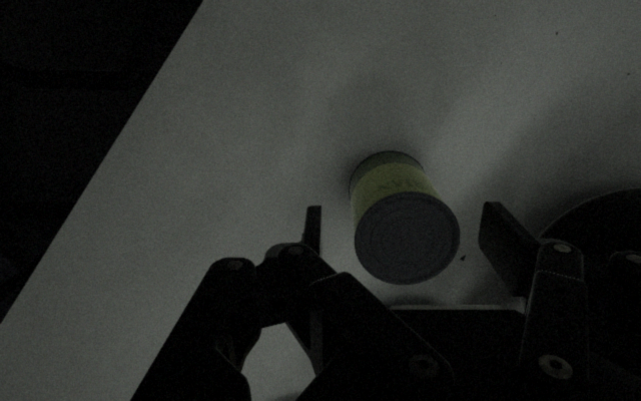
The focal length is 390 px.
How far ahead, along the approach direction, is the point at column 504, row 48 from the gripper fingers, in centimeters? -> Approximately 4.7 centimeters.
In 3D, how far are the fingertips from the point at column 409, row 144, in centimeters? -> approx 5.2 centimeters
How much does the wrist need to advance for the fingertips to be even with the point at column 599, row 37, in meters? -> 0.046 meters ahead.
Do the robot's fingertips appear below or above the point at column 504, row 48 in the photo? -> In the photo, the robot's fingertips are below the point at column 504, row 48.
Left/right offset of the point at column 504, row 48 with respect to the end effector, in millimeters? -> About 53 millimeters right.
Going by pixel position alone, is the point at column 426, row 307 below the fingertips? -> Yep.
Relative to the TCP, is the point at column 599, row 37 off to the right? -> Yep
